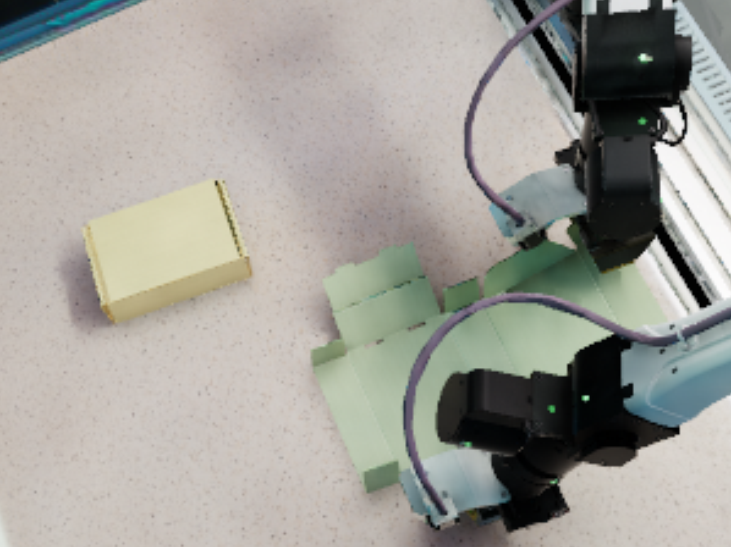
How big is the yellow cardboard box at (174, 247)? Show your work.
True size ≈ 15.7 cm
Edge pixels: (93, 275), (239, 225)
Size in pixels = √((239 - 93)² + (275 - 225)²) = 154 px
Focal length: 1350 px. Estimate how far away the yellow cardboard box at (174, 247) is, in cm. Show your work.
Depth = focal length × true size / size in pixels = 1350 × 15.7 / 154 = 137.6 cm
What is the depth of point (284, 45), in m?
1.488
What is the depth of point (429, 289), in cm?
131.2
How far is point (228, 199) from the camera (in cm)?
137.5
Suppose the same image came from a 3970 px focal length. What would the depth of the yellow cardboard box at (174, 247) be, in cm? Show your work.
Depth = focal length × true size / size in pixels = 3970 × 15.7 / 154 = 404.7 cm
